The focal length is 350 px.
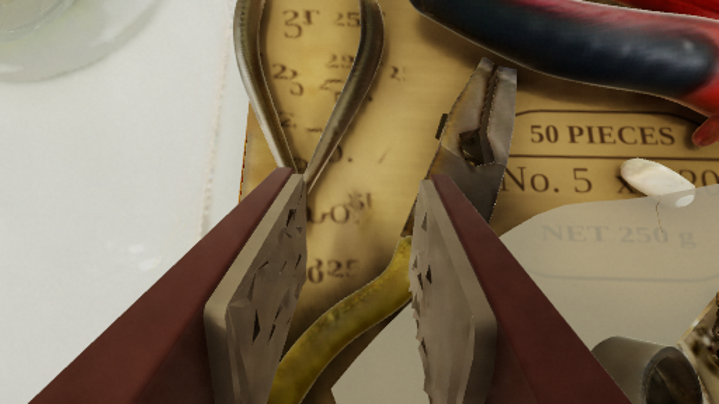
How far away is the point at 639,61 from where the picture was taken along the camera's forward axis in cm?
8.6

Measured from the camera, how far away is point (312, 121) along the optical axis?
111 millimetres

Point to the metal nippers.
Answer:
(370,23)

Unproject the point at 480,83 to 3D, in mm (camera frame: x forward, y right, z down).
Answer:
(104, 36, -35)

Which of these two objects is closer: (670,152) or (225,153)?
(670,152)

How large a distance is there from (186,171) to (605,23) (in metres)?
0.151

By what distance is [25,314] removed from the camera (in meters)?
0.136

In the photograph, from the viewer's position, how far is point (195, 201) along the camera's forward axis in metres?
0.146

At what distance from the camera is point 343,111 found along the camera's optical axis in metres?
0.104

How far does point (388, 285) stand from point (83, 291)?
12.7 cm

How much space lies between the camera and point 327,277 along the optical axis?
3.92 inches

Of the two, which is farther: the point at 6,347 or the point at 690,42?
the point at 6,347

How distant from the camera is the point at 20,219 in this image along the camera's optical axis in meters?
0.145

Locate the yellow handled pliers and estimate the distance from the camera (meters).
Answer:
[492, 152], 0.097 meters

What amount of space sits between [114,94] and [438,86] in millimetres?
144

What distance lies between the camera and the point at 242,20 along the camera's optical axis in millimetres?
111

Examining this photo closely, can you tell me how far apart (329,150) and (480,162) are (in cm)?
4.5

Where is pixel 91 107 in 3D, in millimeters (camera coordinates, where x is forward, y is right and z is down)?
(157, -120, -43)

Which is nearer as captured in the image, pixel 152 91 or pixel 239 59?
pixel 239 59
